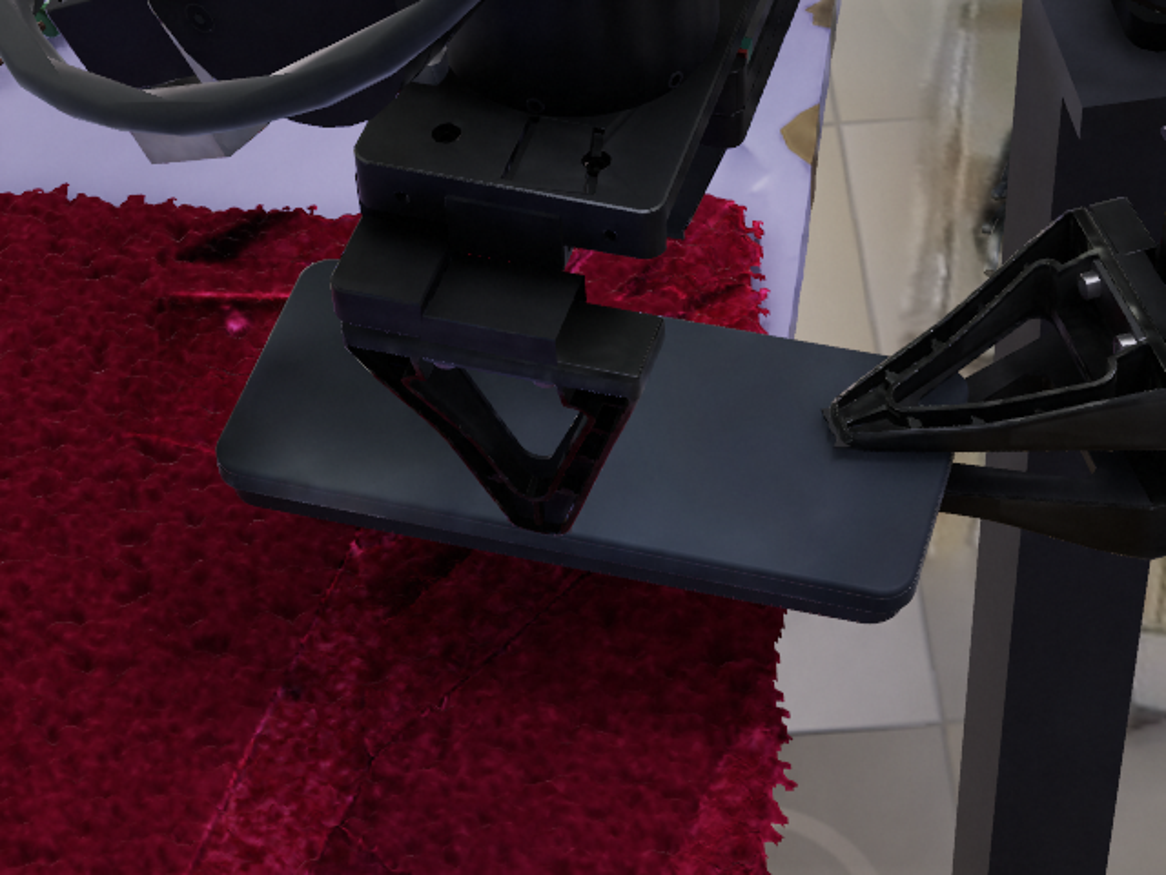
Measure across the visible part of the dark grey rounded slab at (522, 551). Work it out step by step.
Actual span ~ 15.3 cm
Endpoints: (240, 499), (890, 619)
Span in the image = sqrt((890 - 240)**2 + (619 - 499)**2) = 661 px
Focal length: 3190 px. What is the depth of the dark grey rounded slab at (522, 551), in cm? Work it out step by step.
Distance = focal length * actual span / span in the image = 3190 * 15.3 / 661 = 73.8 cm
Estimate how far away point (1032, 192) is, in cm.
106.1
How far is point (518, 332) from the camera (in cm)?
62.0
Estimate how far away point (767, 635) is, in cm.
77.2
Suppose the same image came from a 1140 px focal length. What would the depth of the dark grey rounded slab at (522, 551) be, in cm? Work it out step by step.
Distance = focal length * actual span / span in the image = 1140 * 15.3 / 661 = 26.4 cm
